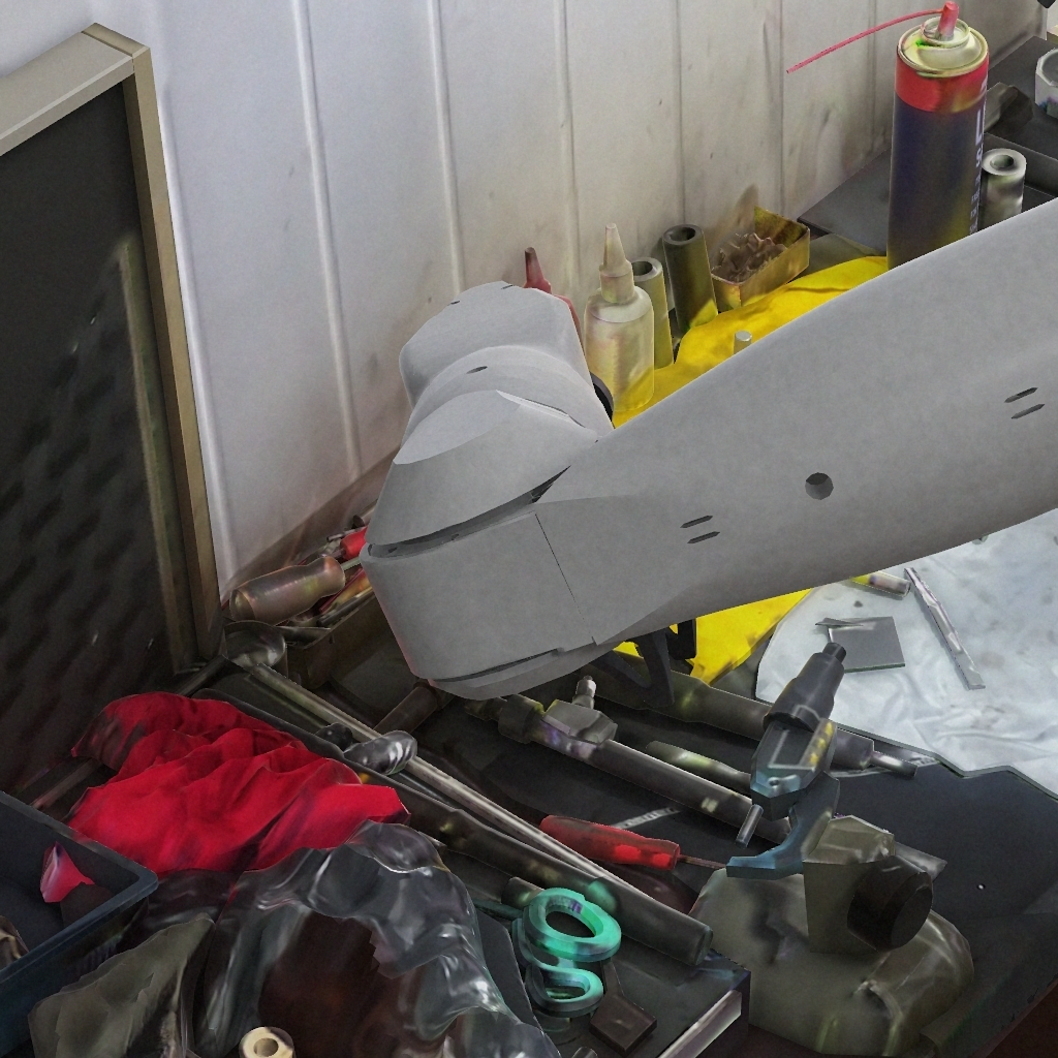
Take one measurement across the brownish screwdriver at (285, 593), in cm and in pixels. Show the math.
Physical span ≈ 7.0 cm
Endpoints: (231, 613), (343, 573)
Span in the image = √((343 − 231)² + (613 − 573)²) = 119 px
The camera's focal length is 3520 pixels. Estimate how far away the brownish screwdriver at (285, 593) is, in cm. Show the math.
Depth = focal length × physical span ÷ span in the image = 3520 × 7.0 ÷ 119 = 207.1 cm
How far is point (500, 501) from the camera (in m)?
1.421
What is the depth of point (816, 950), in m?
1.838
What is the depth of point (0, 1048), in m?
1.766
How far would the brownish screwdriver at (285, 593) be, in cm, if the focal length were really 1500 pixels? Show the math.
Depth = focal length × physical span ÷ span in the image = 1500 × 7.0 ÷ 119 = 88.2 cm
